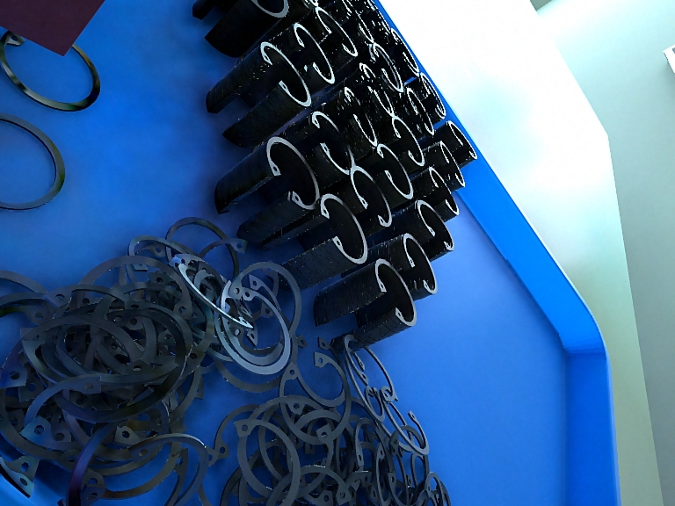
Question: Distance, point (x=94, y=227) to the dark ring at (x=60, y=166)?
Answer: 0.9 in

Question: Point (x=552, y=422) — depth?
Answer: 15.8 in

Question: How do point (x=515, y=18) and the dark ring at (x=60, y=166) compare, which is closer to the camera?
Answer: The dark ring at (x=60, y=166)

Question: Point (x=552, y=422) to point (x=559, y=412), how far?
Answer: 0.8 in

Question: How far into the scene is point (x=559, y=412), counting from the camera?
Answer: 16.4 in

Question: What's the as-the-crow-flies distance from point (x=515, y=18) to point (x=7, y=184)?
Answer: 36.7 in

